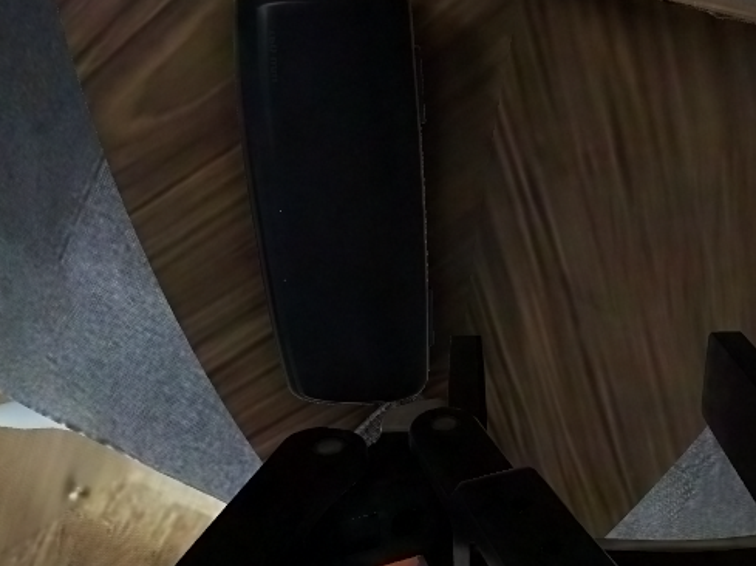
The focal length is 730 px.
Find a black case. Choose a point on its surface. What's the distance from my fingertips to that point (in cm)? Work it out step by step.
Where the fingertips would meet: pixel (590, 367), depth ≈ 17.0 cm
Black case: pixel (330, 178), depth ≈ 25.1 cm
Ahead = object depth - fingertip depth = 25.1 - 17.0 = 8.1 cm
Right of the fingertips ≈ -7.7 cm
Down from the fingertips ≈ -6.0 cm
Distance = √(ahead² + right² + down²) = √(8.1² + (-7.7)² + (-6.0)²) = 12.7 cm
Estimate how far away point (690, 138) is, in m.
0.285
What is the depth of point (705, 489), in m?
0.912
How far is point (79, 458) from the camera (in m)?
1.434
